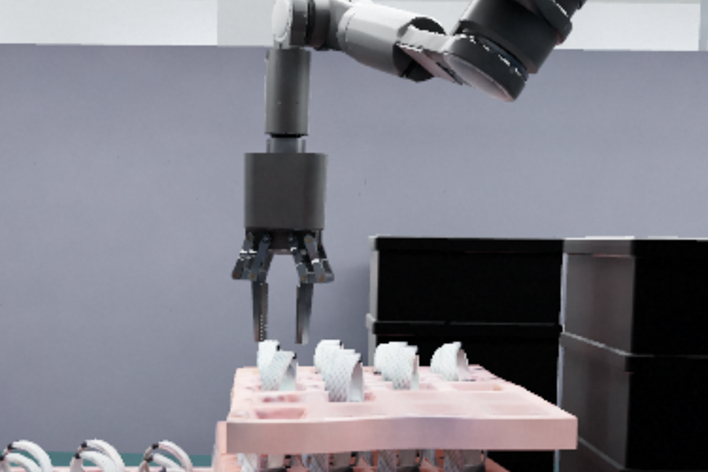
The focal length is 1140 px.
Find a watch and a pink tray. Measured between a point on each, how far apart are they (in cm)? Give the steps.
Watch: pixel (348, 374), depth: about 113.1 cm
Pink tray: pixel (387, 414), depth: about 104.9 cm
Offset in the image plane: about 4.6 cm
Depth offset = 113.1 - 104.9 = 8.2 cm
Total distance = sqrt(offset in the image plane^2 + depth offset^2) = sqrt(4.6^2 + 8.2^2) = 9.4 cm
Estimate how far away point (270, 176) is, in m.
1.21
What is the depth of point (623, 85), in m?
1.69
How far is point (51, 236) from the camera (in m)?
1.74
